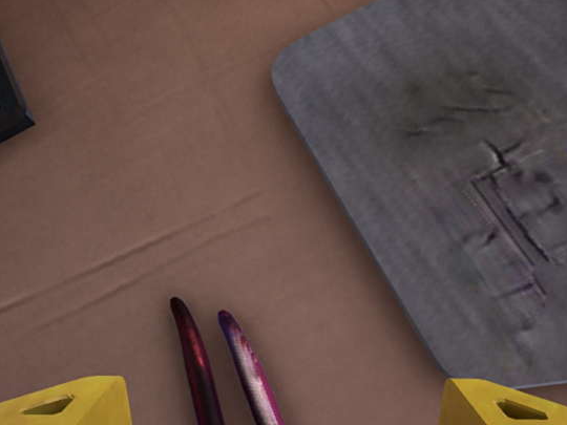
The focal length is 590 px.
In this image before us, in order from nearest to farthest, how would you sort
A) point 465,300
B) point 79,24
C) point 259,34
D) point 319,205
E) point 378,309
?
point 465,300, point 378,309, point 319,205, point 259,34, point 79,24

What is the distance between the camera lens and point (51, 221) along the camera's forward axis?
375mm

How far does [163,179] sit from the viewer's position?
1.225ft

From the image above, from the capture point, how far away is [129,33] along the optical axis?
0.425 m

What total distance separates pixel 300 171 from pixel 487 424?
292 millimetres

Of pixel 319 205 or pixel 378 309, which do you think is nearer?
pixel 378 309

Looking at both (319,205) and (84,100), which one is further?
(84,100)

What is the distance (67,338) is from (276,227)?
0.138 m

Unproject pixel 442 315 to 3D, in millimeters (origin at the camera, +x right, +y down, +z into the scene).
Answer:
(81, 52, 298)

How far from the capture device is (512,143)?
1.075ft

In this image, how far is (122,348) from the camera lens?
1.099 ft

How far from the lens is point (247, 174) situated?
36.5 centimetres

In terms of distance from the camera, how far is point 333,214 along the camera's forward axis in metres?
0.346

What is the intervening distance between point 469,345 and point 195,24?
28.3 cm

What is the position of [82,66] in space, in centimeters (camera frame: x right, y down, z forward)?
(-14.4, -10.5, 42.0)

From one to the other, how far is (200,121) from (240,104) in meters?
0.029

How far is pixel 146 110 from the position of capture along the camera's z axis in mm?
396
